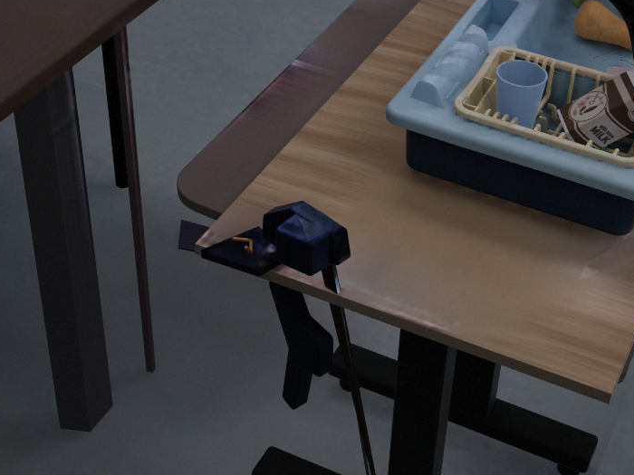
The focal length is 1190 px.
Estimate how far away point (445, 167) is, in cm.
115.4
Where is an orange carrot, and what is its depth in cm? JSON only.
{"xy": [600, 20], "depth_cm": 132.3}
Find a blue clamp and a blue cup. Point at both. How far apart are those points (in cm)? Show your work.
Blue clamp: pixel (282, 232), depth ~ 98.7 cm
Blue cup: pixel (515, 97), depth ~ 110.0 cm
Gap in the image plane ~ 23.4 cm
Depth gap = 110.0 - 98.7 = 11.3 cm
Distance = sqrt(gap in the image plane**2 + depth gap**2) = sqrt(23.4**2 + 11.3**2) = 26.0 cm
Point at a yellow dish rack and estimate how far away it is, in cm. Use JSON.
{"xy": [480, 103], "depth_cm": 112.1}
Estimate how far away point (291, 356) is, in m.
1.11
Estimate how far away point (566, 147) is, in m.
1.08
